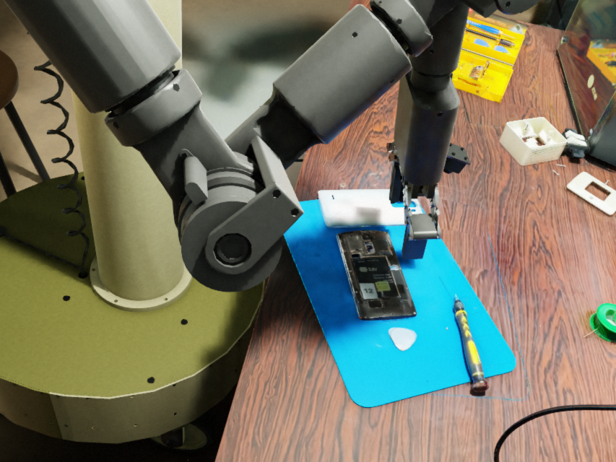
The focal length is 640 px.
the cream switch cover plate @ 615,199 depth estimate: 94.0 centimetres
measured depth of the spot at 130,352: 112.6 centimetres
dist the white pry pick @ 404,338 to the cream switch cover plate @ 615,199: 45.0 centimetres
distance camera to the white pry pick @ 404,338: 71.5 centimetres
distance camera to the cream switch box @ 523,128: 101.7 centimetres
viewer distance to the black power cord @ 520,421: 54.5 centimetres
